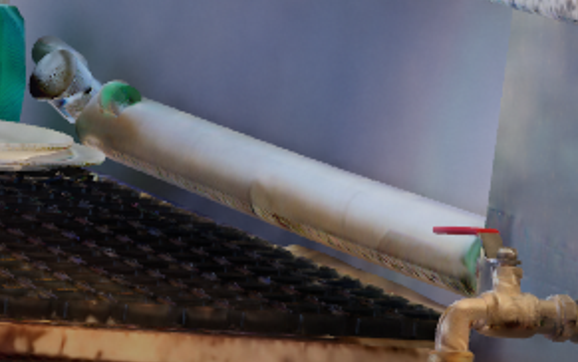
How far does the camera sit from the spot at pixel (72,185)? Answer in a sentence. I'd say 368 cm.
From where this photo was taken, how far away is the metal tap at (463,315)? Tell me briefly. Maybe 278 cm.
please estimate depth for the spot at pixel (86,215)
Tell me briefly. Estimated at 348 cm.
